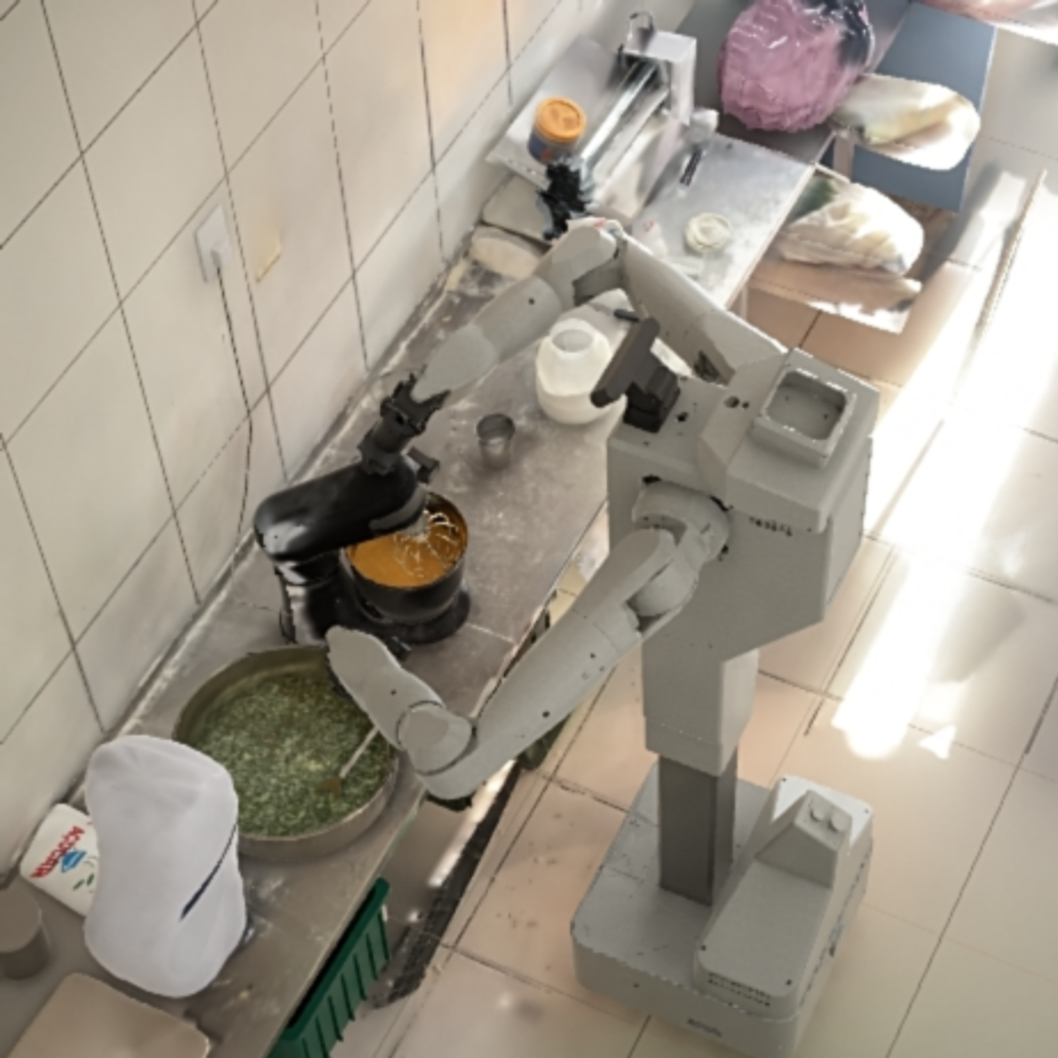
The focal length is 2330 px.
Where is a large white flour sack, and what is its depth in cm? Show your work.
Pixel: (145, 898)
Edges: (98, 865), (238, 868)
Size in the image = sqrt((238 - 98)^2 + (868 - 865)^2) = 140 px
Real size ≈ 23.8 cm
Distance = focal length * real size / size in the image = 2330 * 23.8 / 140 = 396.1 cm
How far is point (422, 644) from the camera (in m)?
4.362
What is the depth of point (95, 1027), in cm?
388.5
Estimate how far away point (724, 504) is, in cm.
357.0
